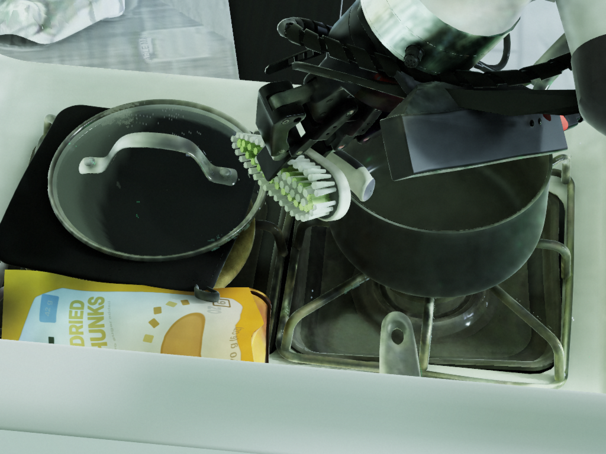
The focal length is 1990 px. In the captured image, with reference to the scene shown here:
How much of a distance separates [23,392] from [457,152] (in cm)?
56.8

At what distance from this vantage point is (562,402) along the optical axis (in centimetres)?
66.9

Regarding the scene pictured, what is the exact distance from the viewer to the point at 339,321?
1.531 m

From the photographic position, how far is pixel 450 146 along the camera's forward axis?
1.195 meters

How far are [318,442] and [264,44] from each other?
4.357 feet

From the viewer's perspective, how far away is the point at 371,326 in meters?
1.529

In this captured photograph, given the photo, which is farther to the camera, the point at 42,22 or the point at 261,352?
the point at 42,22

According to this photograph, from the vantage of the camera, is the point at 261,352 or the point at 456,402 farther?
the point at 261,352

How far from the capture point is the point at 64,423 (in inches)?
26.08

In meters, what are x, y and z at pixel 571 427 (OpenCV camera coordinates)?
(0.089, 0.067, 0.661)

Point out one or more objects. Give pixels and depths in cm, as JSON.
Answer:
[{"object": "scrubbing brush", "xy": [326, 188], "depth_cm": 133.4}, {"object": "clear pot lid", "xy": [158, 190], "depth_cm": 149.8}, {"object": "grate", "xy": [558, 356], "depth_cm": 145.0}]

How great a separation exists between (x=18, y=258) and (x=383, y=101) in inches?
14.17

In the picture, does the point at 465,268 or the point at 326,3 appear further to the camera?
the point at 326,3

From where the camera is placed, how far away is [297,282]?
1534mm

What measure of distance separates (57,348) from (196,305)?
740mm

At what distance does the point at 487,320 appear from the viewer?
1.535 m

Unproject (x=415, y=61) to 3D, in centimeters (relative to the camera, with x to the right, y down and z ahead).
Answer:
(6.7, -9.9, 119.0)

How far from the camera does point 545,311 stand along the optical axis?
153.6 cm
